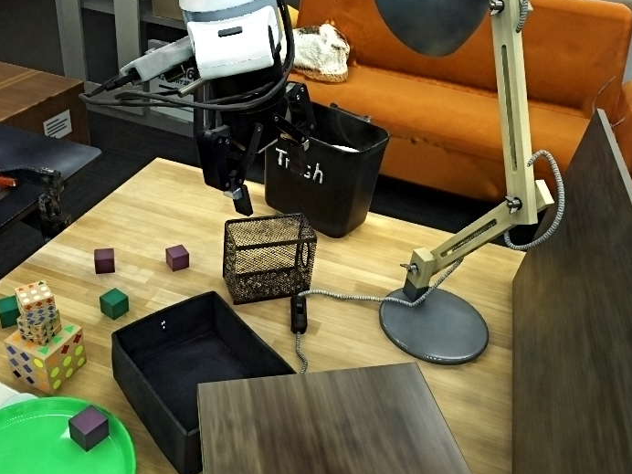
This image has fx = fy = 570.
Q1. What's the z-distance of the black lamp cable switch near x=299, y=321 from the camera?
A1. 28.7 in

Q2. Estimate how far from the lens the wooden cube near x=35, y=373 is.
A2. 23.6 in

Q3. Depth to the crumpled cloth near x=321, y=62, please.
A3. 97.2 in

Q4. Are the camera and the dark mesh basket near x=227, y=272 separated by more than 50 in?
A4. no

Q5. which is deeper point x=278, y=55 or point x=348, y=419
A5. point x=278, y=55

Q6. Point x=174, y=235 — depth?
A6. 34.6 in

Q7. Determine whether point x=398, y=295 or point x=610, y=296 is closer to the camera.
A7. point x=610, y=296

